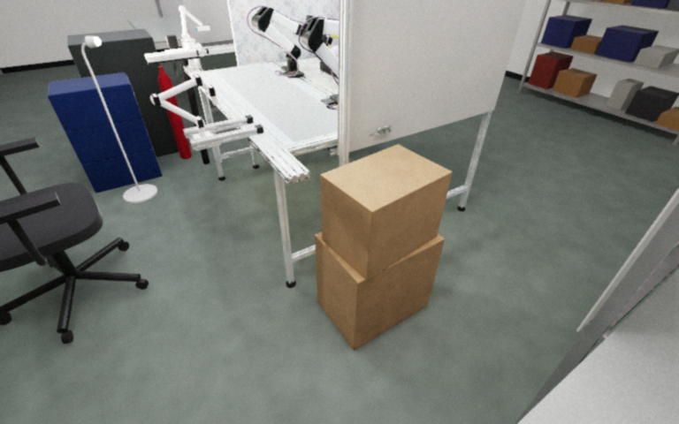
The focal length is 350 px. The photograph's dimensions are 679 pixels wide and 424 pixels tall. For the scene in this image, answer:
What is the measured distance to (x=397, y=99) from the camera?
153.8cm

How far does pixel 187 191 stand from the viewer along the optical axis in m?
2.535

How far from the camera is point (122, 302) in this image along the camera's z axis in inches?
69.15

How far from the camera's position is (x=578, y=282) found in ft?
6.201

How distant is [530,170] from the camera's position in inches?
110.52

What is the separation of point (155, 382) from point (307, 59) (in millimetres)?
2100

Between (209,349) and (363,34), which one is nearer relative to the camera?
(363,34)

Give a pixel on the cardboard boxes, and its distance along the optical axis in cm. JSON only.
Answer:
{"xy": [378, 200], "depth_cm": 114.5}

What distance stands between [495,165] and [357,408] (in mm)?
2234

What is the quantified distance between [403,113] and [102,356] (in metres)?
1.706

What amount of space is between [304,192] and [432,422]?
1646 mm

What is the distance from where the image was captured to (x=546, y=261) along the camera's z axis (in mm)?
2014

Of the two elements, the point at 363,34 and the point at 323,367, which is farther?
the point at 323,367

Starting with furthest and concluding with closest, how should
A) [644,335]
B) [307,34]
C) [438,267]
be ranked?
[438,267], [307,34], [644,335]

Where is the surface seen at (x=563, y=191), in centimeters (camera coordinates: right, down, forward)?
(164.1, -15.2, 258.2)

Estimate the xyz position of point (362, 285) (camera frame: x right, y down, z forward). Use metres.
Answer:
(0.087, 0.274, 1.311)

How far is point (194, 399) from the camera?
4.559ft

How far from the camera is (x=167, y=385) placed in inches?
56.39
